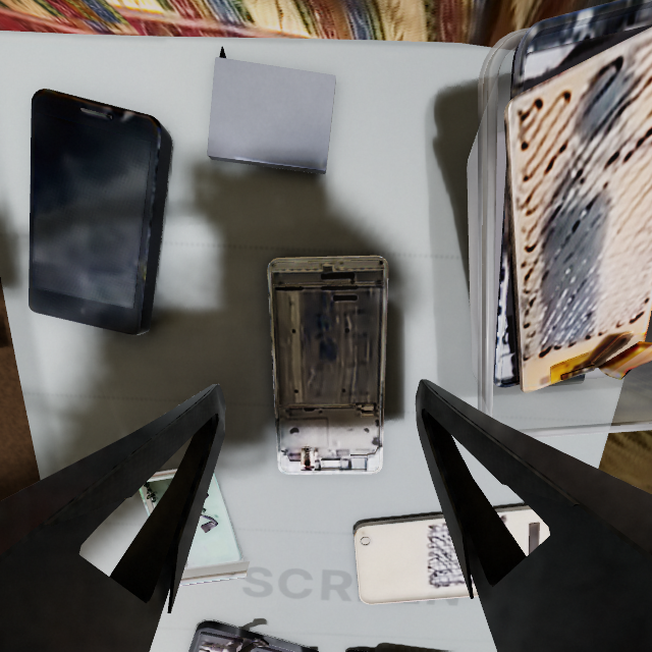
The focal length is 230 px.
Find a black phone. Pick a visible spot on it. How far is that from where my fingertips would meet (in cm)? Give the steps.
Where the fingertips would meet: at (319, 395), depth ≈ 10.0 cm
Black phone: at (84, 152), depth ≈ 10.8 cm
Ahead = object depth - fingertip depth = 10.8 - 10.0 = 0.8 cm
Right of the fingertips ≈ -11.2 cm
Down from the fingertips ≈ -11.3 cm
Distance = √(ahead² + right² + down²) = √(0.8² + (-11.2)² + (-11.3)²) = 15.9 cm
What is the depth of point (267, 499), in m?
0.156
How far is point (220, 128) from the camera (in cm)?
11.2
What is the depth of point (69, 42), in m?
0.111
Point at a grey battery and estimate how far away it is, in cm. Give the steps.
Location: (280, 115)
Edges: (211, 102), (332, 117)
Apparent span = √((332 - 211)² + (117 - 102)²) = 122 px
True span ≈ 5.9 cm
Depth = focal length × true span / apparent span = 230 × 5.9 / 122 = 11.1 cm
